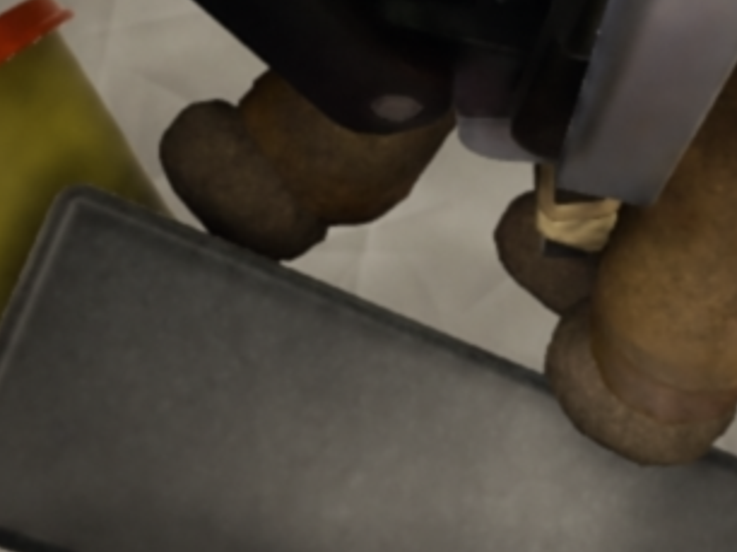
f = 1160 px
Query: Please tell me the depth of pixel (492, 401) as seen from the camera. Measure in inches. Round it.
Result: 7 in
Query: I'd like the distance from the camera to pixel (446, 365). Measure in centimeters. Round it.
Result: 17 cm
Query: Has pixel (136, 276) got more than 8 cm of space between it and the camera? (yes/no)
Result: Yes
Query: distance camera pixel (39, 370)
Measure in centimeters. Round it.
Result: 16 cm
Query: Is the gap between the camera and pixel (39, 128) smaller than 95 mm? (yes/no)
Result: No
